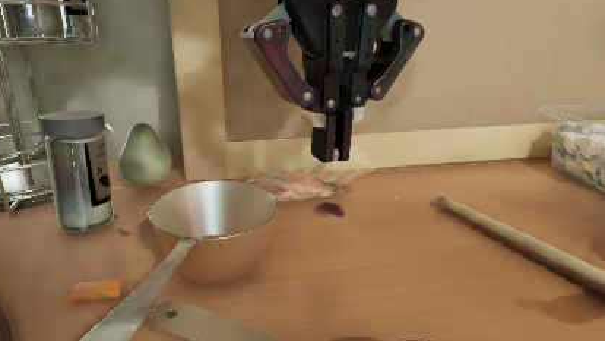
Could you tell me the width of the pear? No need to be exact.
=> It's about 5 centimeters across.
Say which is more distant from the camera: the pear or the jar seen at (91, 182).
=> The pear.
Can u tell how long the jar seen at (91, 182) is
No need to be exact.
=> Approximately 9 centimeters.
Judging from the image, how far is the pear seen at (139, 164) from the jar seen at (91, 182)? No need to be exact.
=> 7 centimeters
